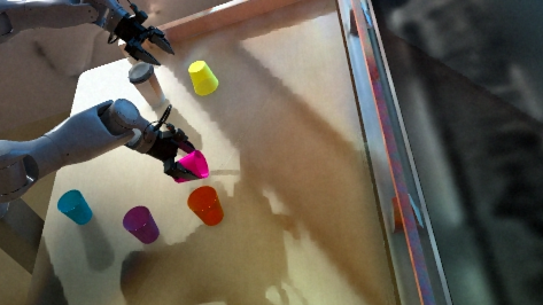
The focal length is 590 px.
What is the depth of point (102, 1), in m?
1.60
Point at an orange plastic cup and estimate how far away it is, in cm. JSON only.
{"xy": [201, 200], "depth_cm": 146.6}
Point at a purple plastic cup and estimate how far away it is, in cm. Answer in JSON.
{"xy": [136, 218], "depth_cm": 151.1}
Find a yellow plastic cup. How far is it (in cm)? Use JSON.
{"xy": [203, 78], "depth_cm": 173.5}
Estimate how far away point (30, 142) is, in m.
1.27
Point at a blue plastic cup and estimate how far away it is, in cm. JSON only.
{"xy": [82, 213], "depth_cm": 161.0}
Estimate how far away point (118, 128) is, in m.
1.38
